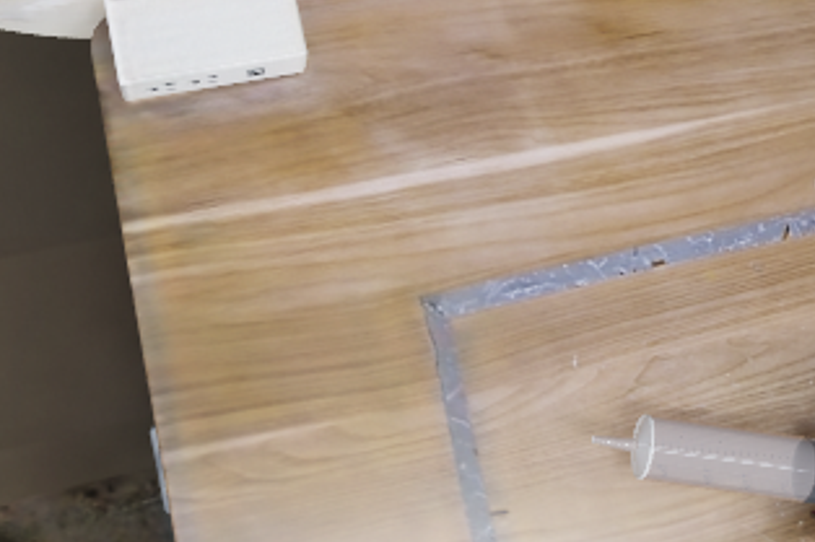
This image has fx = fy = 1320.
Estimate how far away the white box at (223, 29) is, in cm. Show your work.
Physical size ≈ 14.0 cm
Edges: (112, 48), (300, 17)
Apparent size = √((300 − 112)² + (48 − 17)²) = 191 px
Depth = focal length × physical size ÷ apparent size = 1320 × 14.0 ÷ 191 = 96.8 cm
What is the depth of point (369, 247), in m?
1.011
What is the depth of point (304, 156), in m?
1.017
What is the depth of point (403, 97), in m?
1.041
